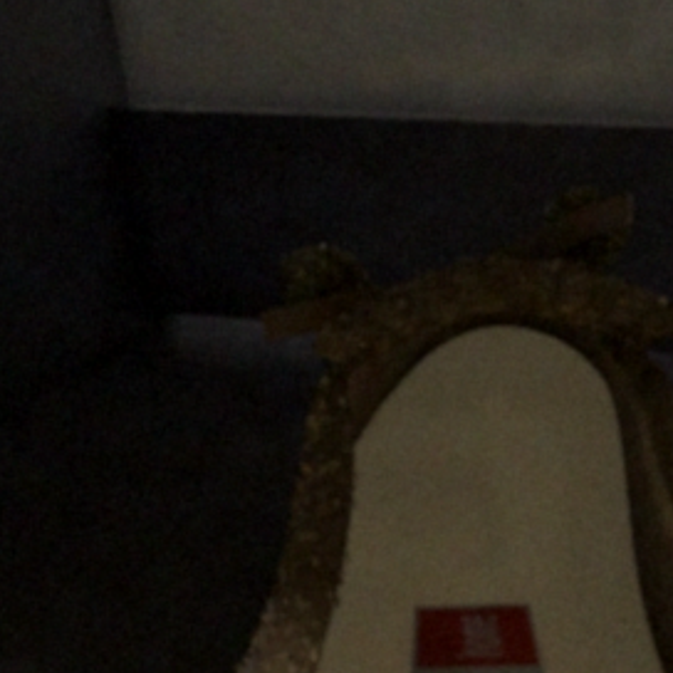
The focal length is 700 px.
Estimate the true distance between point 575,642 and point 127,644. 10.4 cm
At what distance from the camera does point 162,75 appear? 32.3 cm
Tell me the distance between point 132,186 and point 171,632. 21.3 cm
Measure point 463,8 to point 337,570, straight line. 24.3 cm
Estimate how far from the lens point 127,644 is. 17.1 cm
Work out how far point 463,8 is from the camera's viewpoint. 26.9 cm
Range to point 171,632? 17.2 cm
